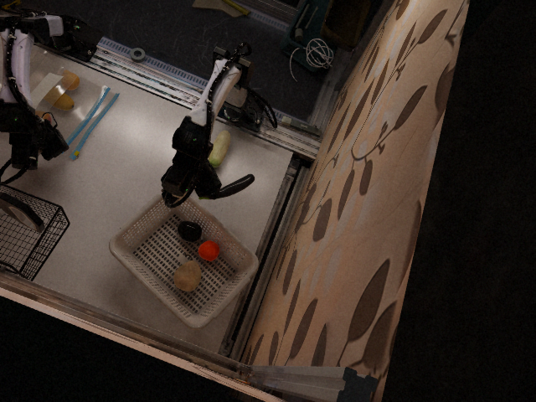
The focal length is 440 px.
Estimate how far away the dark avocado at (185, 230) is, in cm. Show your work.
True span ≈ 7.5 cm
Opposite edges: (176, 228), (201, 235)
Span in the image = √((201 − 176)² + (235 − 228)²) = 26 px
Depth = focal length × true span ÷ span in the image = 440 × 7.5 ÷ 26 = 126.9 cm
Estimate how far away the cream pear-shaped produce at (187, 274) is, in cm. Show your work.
True span ≈ 8.8 cm
Opposite edges: (180, 289), (195, 261)
Span in the image = √((195 − 180)² + (289 − 261)²) = 32 px
Depth = focal length × true span ÷ span in the image = 440 × 8.8 ÷ 32 = 121.0 cm
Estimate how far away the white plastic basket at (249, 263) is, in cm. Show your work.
True span ≈ 35.6 cm
Opposite edges: (136, 212), (232, 301)
Span in the image = √((232 − 136)² + (301 − 212)²) = 131 px
Depth = focal length × true span ÷ span in the image = 440 × 35.6 ÷ 131 = 119.6 cm
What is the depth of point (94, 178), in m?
1.321
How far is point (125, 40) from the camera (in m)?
1.508
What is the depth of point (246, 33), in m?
1.617
